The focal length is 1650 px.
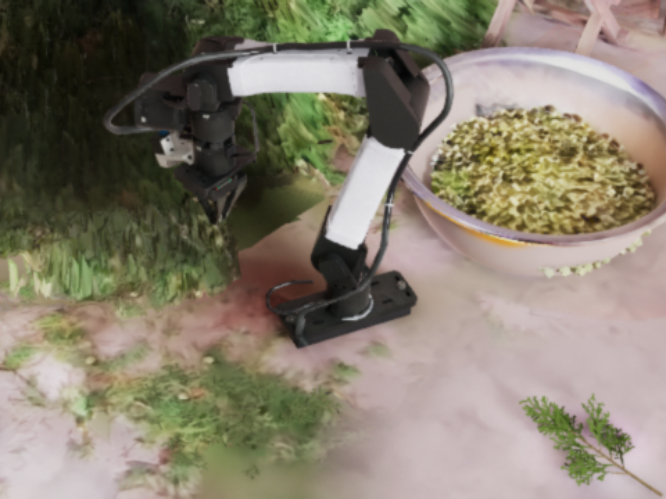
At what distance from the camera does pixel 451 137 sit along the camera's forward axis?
8.546ft

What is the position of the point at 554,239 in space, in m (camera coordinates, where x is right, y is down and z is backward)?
(0.308, -0.014, -2.301)

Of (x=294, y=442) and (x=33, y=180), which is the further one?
(x=33, y=180)

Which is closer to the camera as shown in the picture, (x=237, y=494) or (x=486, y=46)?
(x=237, y=494)

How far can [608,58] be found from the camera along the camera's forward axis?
288.6 cm

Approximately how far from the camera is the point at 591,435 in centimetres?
220.2

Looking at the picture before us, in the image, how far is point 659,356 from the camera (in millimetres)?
2356

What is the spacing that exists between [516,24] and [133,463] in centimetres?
119.9

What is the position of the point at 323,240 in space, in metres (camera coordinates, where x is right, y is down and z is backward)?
(-0.012, -0.012, -2.247)

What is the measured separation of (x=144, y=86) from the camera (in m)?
2.074

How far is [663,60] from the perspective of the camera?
2.892 m

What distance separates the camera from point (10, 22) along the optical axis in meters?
2.424

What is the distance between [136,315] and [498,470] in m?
0.561

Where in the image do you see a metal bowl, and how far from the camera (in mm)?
[623,111], 2600 mm

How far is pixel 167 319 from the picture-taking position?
2.351 metres

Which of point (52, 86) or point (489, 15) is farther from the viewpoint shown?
point (489, 15)

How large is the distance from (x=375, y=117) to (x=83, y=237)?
0.553m

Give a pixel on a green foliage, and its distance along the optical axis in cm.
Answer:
(103, 179), 251.3 cm

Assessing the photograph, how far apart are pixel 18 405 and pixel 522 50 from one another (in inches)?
38.78
